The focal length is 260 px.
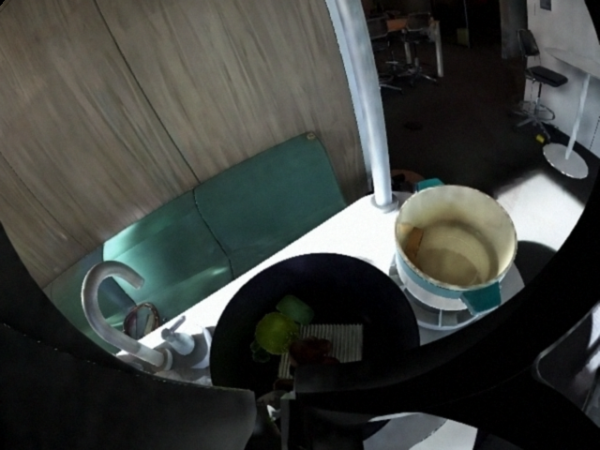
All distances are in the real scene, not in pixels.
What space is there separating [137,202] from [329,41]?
55.72 inches

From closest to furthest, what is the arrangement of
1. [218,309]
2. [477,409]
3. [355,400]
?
[477,409] < [355,400] < [218,309]

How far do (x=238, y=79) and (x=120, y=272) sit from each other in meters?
1.157

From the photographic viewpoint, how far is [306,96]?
127.2 centimetres

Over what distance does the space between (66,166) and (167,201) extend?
688mm

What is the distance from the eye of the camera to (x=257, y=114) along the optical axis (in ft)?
4.132

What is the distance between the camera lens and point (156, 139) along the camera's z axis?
3.749ft

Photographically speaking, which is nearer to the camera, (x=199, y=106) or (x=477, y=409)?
(x=477, y=409)

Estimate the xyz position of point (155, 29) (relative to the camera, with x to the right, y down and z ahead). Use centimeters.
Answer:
(-66.1, -89.2, 79.3)

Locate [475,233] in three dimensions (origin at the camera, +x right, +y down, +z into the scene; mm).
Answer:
(208, 11, 253)

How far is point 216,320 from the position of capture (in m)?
0.321

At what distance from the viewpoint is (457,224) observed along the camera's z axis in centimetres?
27.0

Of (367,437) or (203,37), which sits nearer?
(367,437)

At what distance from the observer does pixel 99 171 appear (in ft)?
3.632

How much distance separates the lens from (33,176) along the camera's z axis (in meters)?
0.909

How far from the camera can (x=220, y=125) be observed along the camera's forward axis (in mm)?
1229

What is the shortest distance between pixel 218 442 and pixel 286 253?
0.327 meters
